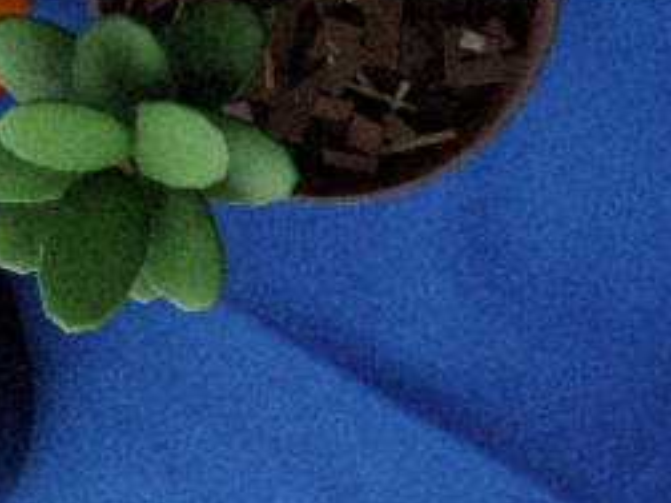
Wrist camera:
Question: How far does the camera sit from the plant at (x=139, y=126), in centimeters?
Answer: 24.3

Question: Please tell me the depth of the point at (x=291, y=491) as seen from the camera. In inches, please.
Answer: 19.4

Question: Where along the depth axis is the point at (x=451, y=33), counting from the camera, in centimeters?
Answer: 30.3

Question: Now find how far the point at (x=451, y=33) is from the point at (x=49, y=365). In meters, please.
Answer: 0.237

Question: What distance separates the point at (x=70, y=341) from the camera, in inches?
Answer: 18.4

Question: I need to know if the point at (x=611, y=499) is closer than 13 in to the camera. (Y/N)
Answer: N

